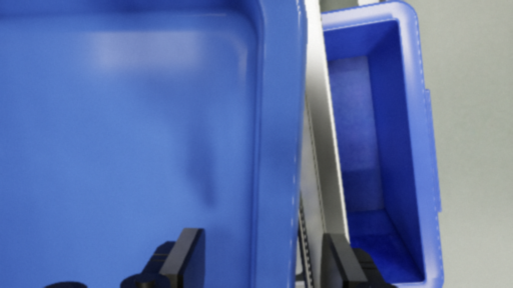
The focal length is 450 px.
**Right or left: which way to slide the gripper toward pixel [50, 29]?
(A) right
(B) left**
B

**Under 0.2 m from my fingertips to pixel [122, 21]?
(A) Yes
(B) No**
A

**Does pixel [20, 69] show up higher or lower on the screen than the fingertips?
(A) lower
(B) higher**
B

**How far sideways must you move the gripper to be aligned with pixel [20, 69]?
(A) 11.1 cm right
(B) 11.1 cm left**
B

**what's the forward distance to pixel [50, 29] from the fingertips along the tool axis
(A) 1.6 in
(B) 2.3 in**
B

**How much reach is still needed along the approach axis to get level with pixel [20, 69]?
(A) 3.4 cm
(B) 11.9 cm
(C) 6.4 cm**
C

